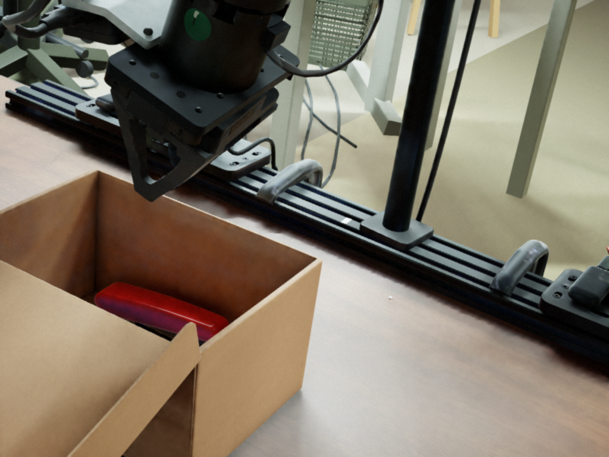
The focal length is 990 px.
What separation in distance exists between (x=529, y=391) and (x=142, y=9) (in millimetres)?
385

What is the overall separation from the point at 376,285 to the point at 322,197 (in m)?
0.12

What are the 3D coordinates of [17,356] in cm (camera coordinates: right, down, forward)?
(-15.5, 6.9, 53.6)

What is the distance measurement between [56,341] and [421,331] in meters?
0.32

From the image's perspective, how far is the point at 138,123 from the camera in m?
0.56

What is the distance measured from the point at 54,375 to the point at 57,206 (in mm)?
187

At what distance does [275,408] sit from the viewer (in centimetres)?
64.9

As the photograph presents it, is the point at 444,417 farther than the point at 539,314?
No

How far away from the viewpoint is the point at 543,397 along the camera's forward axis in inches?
27.97

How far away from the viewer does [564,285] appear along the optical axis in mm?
789

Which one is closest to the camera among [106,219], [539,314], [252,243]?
[252,243]

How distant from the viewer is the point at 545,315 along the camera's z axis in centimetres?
77.4

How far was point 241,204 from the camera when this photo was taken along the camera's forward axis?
90.9 cm

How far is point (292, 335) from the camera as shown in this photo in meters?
0.63

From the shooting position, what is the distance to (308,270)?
24.41 inches

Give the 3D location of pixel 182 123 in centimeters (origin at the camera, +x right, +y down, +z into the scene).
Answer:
(-6.3, -5.4, 50.9)

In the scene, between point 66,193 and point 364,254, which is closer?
point 66,193
